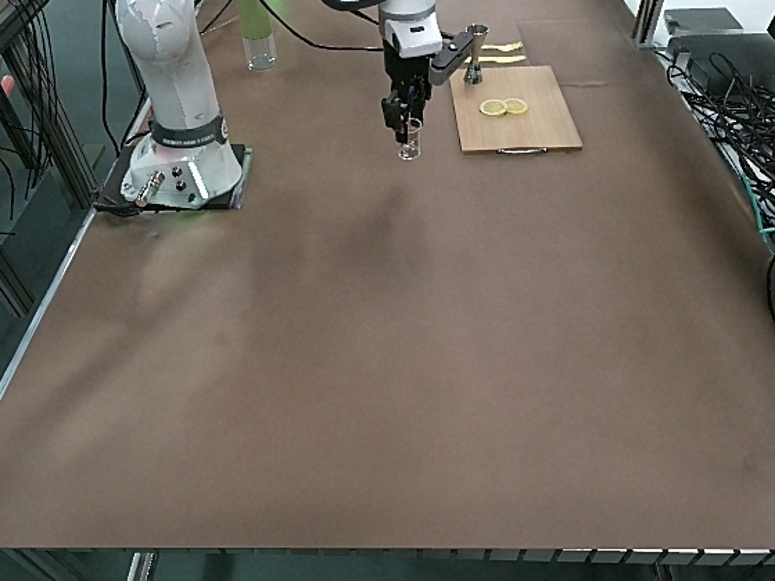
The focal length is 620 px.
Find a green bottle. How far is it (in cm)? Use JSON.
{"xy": [264, 56], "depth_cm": 147.9}
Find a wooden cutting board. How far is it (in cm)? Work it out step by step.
Position in the image: (546, 118)
Endpoints: (454, 113), (566, 108)
Apparent span = sqrt((566 - 454)**2 + (113 - 108)**2) = 112 px
Physical span ~ 23.7 cm
Depth = focal length * physical span / apparent span = 620 * 23.7 / 112 = 131.2 cm
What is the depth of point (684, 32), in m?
1.560
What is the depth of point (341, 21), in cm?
168.6
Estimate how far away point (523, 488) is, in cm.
76.2
